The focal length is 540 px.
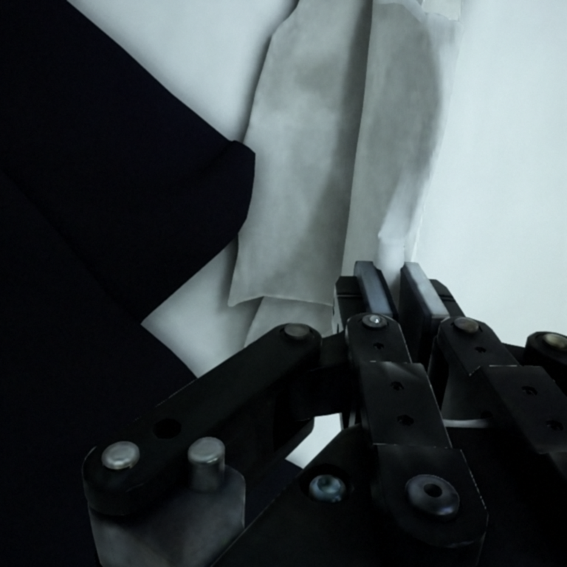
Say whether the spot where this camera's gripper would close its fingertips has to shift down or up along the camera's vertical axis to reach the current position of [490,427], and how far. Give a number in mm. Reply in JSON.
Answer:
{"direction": "down", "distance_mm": 24}

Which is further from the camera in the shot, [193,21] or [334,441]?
[193,21]

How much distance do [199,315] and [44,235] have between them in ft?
0.23

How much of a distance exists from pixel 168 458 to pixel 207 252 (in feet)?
0.37

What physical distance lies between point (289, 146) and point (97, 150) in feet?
0.23

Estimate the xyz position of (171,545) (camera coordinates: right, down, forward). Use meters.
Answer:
(-0.016, 0.038, 0.077)

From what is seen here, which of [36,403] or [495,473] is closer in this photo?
[495,473]

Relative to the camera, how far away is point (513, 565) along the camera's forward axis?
0.230ft

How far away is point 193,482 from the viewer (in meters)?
0.09

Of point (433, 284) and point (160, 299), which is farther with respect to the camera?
point (160, 299)

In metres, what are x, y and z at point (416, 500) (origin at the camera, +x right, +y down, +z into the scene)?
(0.017, 0.027, 0.066)

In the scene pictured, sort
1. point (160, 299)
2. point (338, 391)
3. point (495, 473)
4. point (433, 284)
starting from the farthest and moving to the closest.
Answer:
point (160, 299), point (433, 284), point (338, 391), point (495, 473)

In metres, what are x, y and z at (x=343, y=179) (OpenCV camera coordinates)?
(0.024, -0.042, 0.216)

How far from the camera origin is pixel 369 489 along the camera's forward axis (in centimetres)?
8.1

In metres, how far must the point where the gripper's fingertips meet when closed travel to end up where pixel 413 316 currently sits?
0.03

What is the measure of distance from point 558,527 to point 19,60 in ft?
0.55

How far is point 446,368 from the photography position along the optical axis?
123 mm

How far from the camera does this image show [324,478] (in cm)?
8.3

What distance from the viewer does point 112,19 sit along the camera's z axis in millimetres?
165

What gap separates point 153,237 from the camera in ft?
0.62

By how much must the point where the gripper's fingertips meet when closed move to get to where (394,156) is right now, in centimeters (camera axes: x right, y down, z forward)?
(0.4, -4.2, 0.2)

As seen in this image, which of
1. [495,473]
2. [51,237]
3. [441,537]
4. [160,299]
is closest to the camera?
[441,537]

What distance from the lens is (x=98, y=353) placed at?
7.78 inches

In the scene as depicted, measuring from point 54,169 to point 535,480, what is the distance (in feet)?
0.51

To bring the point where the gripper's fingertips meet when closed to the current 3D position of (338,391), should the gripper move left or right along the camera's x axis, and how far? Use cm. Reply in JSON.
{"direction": "left", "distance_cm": 1.9}

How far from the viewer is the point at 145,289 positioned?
0.20 m
